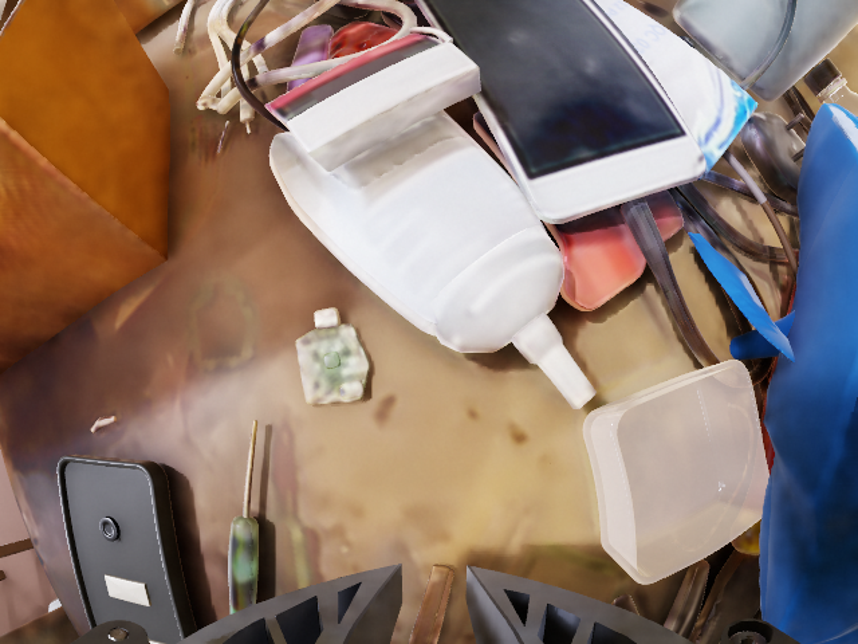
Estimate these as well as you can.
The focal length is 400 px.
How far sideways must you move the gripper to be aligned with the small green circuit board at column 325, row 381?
left by 33 mm
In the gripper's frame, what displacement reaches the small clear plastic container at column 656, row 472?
right by 79 mm, then up by 21 mm, then forward by 35 mm
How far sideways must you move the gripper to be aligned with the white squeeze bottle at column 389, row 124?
left by 12 mm
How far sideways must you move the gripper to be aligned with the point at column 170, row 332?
left by 92 mm
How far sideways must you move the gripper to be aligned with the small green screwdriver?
left by 59 mm
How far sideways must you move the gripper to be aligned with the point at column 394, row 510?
left by 12 mm
